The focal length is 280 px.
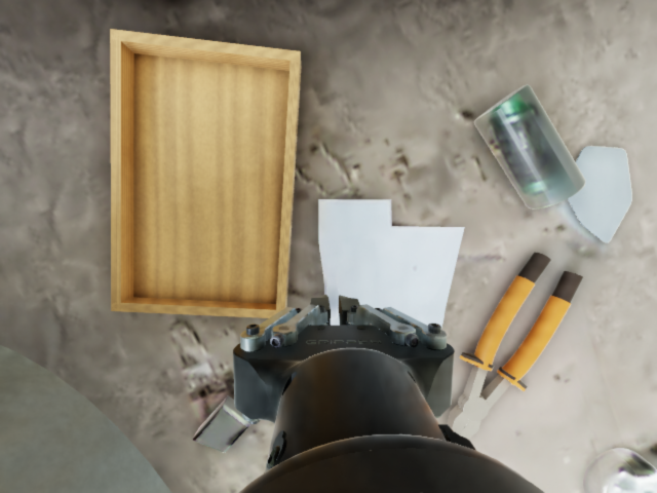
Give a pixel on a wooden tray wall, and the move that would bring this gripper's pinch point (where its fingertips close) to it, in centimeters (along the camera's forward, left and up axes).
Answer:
(198,45), offset (-0.8, 10.8, 20.5)

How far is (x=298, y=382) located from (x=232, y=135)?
23.2 centimetres

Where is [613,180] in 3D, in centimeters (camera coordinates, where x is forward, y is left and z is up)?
(27.5, -28.1, 6.5)

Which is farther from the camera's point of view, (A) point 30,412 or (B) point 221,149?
(B) point 221,149

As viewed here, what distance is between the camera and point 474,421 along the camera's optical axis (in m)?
0.28

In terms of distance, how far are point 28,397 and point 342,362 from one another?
0.23 metres

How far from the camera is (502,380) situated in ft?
0.93

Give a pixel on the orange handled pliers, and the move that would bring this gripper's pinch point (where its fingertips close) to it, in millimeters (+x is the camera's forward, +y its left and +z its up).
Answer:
[522, 286], offset (36, -185, 4)

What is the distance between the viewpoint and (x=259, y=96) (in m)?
0.25

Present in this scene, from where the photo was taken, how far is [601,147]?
273mm

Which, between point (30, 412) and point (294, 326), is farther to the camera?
point (30, 412)

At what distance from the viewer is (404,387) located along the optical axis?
7.6cm

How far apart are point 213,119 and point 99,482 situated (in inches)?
10.86

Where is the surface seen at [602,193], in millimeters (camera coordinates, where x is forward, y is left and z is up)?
(276, -271, 52)

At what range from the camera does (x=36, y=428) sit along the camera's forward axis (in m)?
0.17

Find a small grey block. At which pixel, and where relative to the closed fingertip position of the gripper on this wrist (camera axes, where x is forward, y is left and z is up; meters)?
(226, 424), offset (0.038, 0.103, -0.131)

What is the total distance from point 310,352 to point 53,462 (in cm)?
18.4

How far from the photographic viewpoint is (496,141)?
0.25m

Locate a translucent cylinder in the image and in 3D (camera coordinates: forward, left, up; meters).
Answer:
[517,151], at (0.245, -0.166, 0.083)

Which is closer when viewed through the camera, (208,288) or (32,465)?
(32,465)

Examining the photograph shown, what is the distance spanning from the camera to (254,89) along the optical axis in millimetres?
248
